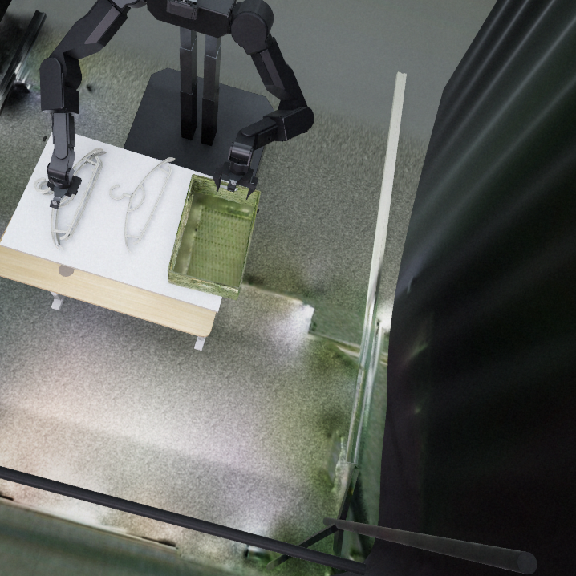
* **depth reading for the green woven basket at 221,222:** 2.38 m
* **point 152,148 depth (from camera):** 2.87 m
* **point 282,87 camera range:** 2.13 m
